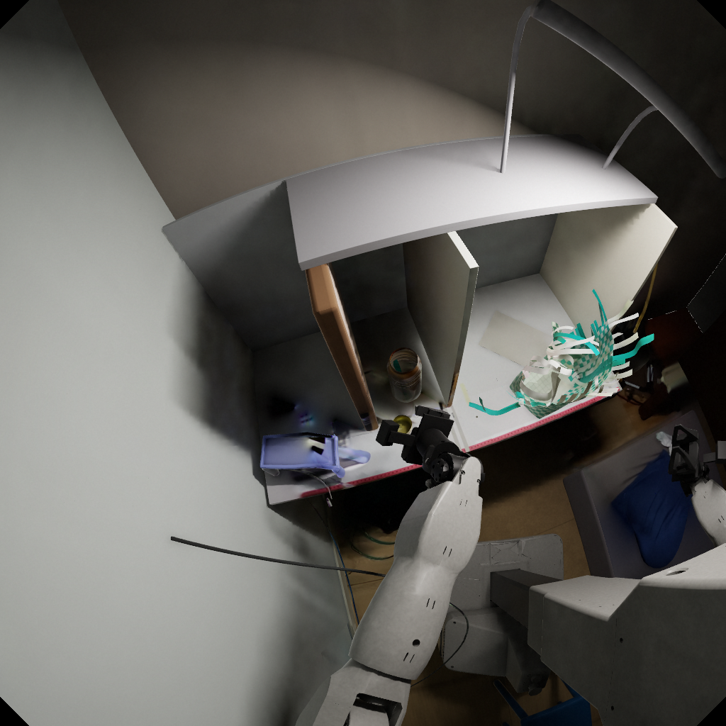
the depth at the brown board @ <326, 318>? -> 46.3 centimeters
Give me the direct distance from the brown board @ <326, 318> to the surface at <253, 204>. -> 38.2 centimeters
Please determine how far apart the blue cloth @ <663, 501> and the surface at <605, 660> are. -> 129.3 centimeters
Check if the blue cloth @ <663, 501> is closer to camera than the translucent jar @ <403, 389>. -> no
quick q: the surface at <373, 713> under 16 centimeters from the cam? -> no
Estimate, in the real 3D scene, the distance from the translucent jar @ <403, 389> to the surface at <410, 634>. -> 59.2 centimeters
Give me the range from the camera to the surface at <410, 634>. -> 30.7 centimeters
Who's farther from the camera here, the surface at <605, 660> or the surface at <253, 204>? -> the surface at <253, 204>
